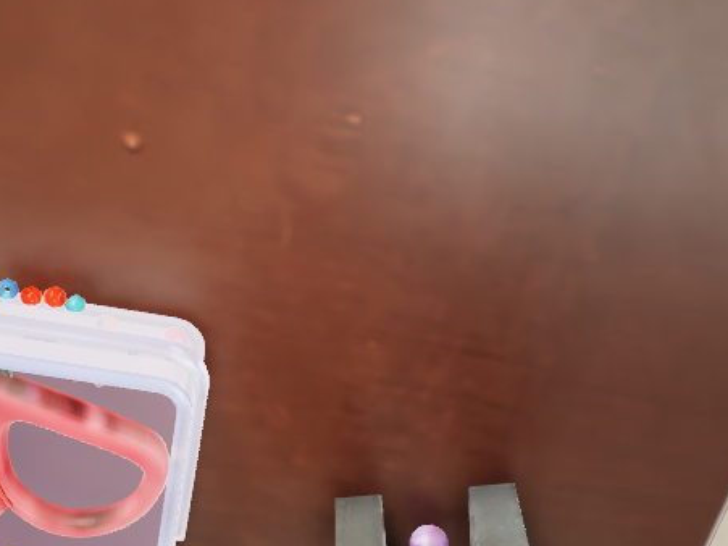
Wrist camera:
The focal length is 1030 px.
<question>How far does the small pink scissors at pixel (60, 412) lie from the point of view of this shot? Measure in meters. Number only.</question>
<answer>0.157</answer>
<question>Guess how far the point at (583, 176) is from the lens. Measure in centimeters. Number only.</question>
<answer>14.9</answer>
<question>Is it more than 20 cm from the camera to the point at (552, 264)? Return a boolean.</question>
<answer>false</answer>
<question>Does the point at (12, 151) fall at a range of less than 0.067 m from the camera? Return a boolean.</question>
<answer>false</answer>
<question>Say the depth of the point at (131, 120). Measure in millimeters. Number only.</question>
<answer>143</answer>
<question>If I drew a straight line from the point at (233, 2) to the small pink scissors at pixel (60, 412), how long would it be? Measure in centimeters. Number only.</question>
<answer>6.7</answer>
